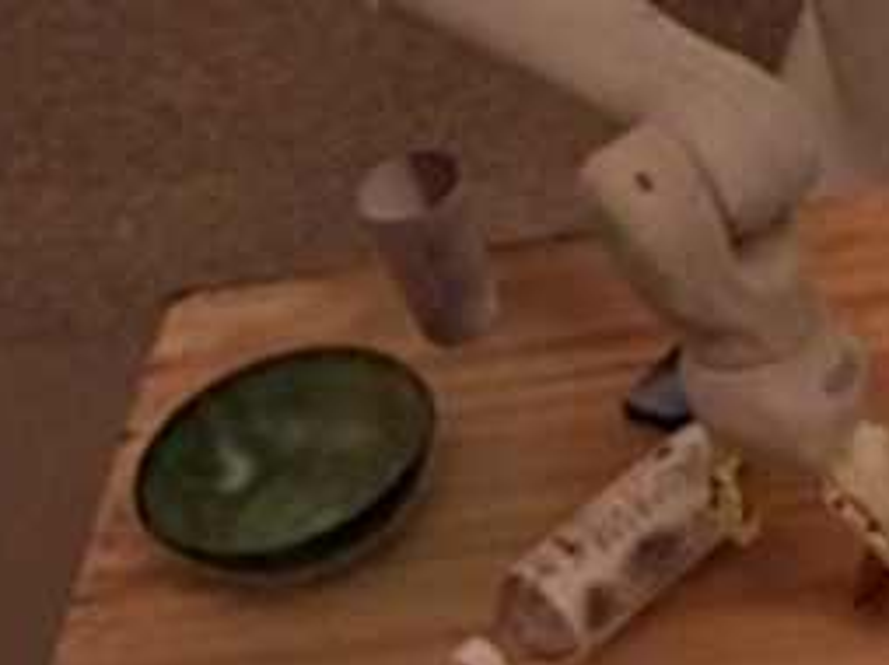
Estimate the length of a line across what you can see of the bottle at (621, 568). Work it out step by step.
True size ≈ 6.4 cm
Edges: (577, 514), (647, 599)
Apparent size = √((647 - 577)² + (599 - 514)²) = 110 px
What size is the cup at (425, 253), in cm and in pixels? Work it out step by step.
True size ≈ 12.8 cm
Edges: (399, 154), (451, 349)
Apparent size = √((451 - 399)² + (349 - 154)²) = 202 px
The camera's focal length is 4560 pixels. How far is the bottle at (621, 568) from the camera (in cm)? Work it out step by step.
Depth = focal length × true size / apparent size = 4560 × 6.4 / 110 = 265.3 cm
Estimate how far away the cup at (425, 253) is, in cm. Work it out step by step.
Depth = focal length × true size / apparent size = 4560 × 12.8 / 202 = 289.0 cm
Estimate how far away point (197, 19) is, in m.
4.145
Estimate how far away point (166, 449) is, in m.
2.823
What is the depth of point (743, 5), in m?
3.943
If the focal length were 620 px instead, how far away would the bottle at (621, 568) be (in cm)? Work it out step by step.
Depth = focal length × true size / apparent size = 620 × 6.4 / 110 = 36.1 cm
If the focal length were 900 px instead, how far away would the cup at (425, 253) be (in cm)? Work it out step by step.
Depth = focal length × true size / apparent size = 900 × 12.8 / 202 = 57.0 cm
